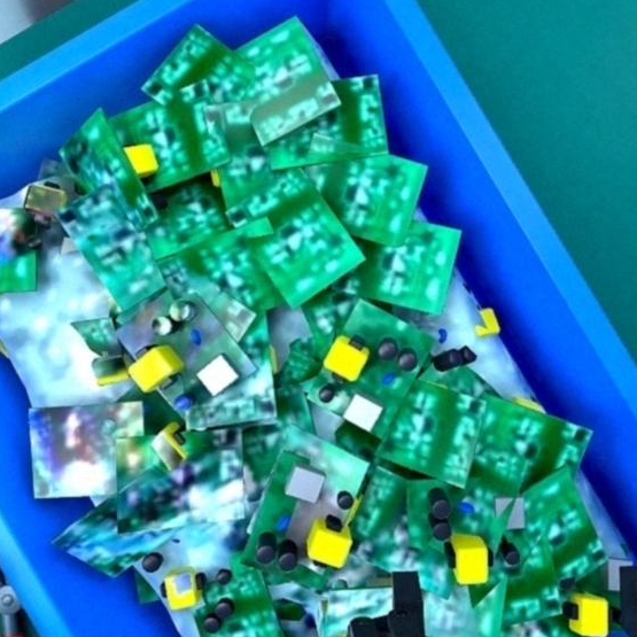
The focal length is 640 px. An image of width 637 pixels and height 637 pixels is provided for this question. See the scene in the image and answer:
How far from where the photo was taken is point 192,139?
0.842 feet

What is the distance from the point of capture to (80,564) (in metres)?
0.280

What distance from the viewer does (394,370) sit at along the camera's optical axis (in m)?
0.264

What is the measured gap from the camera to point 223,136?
25.4cm

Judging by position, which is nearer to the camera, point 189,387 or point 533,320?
point 189,387

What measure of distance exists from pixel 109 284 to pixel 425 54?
153mm

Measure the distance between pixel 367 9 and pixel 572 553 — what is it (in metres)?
0.242

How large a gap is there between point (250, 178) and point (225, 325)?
0.199ft

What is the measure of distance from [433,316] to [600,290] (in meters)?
0.100

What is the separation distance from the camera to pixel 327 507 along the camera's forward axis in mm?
257

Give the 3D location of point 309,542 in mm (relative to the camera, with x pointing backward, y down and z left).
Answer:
(-253, 86, 3)

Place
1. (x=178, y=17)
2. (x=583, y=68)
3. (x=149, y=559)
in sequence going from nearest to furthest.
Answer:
1. (x=178, y=17)
2. (x=149, y=559)
3. (x=583, y=68)

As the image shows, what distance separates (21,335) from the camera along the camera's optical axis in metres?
0.288

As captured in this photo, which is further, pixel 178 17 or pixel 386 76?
pixel 386 76

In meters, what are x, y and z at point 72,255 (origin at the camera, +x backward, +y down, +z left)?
(-0.281, -0.027, 0.104)

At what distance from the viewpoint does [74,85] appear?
10.24 inches

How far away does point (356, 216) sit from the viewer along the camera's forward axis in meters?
0.261
